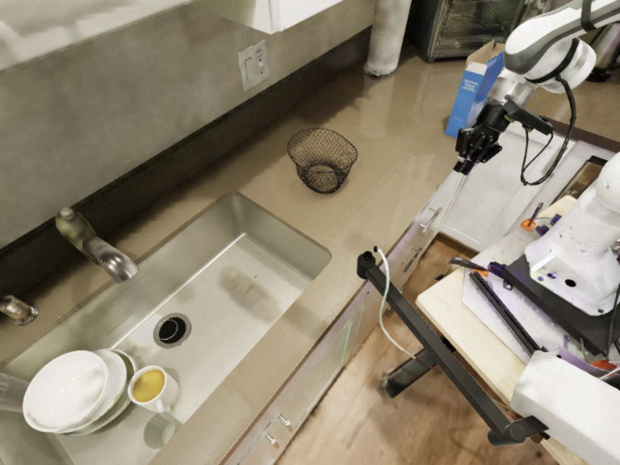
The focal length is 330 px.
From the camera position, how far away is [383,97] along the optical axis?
1.274m

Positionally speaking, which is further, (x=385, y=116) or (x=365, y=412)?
(x=365, y=412)

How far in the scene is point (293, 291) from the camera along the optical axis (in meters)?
1.017

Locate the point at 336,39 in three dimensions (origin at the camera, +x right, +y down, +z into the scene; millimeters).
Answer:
(101, -742, 1277)

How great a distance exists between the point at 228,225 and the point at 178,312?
300 mm

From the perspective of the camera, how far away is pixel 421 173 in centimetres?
101.3

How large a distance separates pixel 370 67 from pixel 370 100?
21.0 cm

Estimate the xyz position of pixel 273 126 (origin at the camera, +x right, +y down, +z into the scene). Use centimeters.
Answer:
(-12.9, -37.2, 116.6)

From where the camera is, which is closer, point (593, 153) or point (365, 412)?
point (593, 153)

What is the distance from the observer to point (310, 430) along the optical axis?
4.573 ft

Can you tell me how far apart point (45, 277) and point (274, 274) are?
0.582 m

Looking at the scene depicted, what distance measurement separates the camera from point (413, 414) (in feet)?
4.683

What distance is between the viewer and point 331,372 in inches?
51.55

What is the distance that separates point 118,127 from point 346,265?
63.7cm

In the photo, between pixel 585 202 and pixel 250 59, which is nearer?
pixel 585 202

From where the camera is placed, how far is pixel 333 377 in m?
1.365

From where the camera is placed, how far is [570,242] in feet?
2.473
